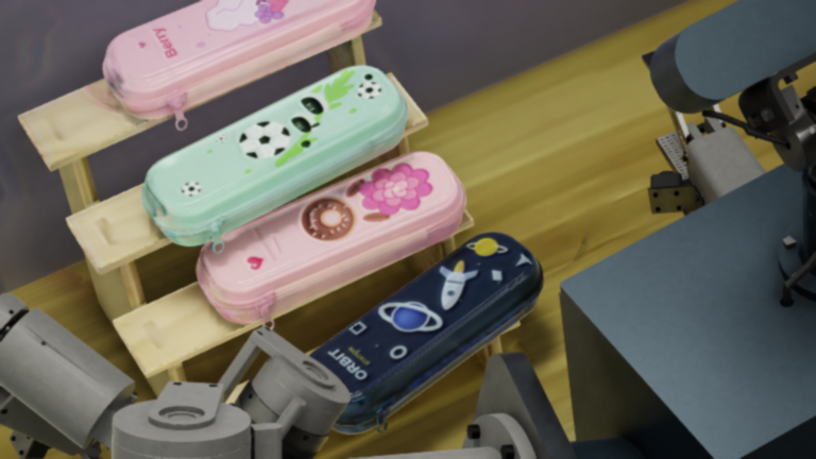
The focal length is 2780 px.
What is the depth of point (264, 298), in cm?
214.7
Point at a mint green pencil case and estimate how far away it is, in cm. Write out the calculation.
Position in the image: (243, 175)
Edge pixels: (156, 223), (404, 98)
Span in the image = √((404 − 156)² + (223 − 98)²) = 278 px
Physical span ≈ 21.8 cm
Distance = focal length × physical span ÷ span in the image = 2780 × 21.8 ÷ 278 = 218.0 cm
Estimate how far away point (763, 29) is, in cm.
143.4
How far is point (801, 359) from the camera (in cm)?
149.7
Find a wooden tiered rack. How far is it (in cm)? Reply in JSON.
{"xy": [53, 134], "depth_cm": 216.1}
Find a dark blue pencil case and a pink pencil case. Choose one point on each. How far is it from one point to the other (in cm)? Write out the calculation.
Dark blue pencil case: pixel (374, 377), depth ≈ 213.8 cm
Pink pencil case: pixel (285, 265), depth ≈ 214.6 cm
Difference in the image plane ≈ 11.1 cm
Depth difference = 214.6 − 213.8 = 0.8 cm
Straight-line distance = √(difference in the image plane² + depth difference²) = √(11.1² + 0.8²) = 11.1 cm
